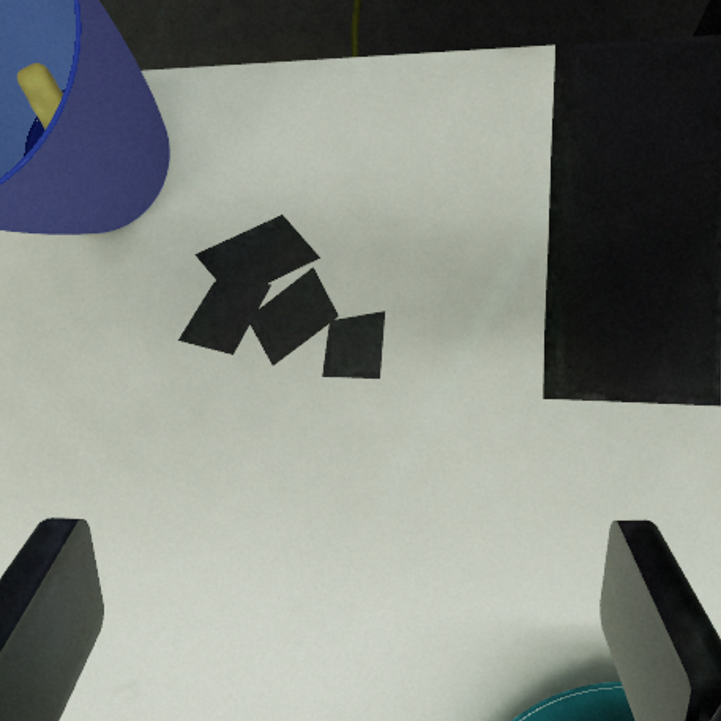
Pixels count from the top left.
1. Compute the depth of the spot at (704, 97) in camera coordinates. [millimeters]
233 mm
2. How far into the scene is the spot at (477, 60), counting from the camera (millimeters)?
246 mm
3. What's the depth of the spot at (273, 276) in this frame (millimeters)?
253 mm
